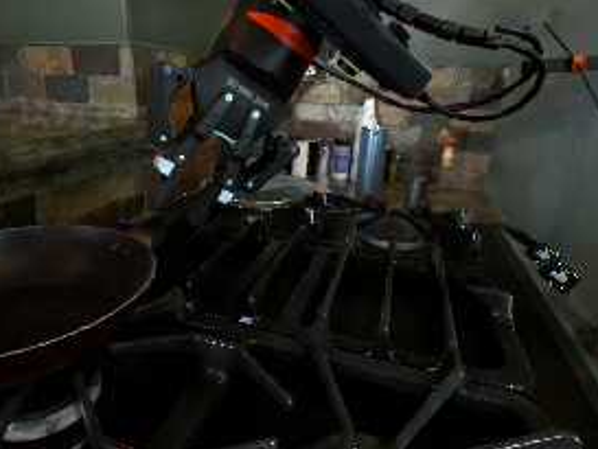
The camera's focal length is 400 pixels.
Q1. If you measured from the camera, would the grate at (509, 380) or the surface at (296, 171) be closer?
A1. The grate at (509, 380).

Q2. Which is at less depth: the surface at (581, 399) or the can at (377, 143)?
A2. The surface at (581, 399).

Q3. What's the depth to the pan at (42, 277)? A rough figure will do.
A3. About 34 centimeters.

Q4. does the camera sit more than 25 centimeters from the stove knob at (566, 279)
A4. Yes.

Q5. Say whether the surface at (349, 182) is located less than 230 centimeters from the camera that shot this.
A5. Yes.

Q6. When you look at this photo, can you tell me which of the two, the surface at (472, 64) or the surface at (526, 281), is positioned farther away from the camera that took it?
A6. The surface at (472, 64).

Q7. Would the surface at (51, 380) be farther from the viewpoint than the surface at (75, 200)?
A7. No.

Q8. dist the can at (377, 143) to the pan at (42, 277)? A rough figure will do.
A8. About 68 centimeters.

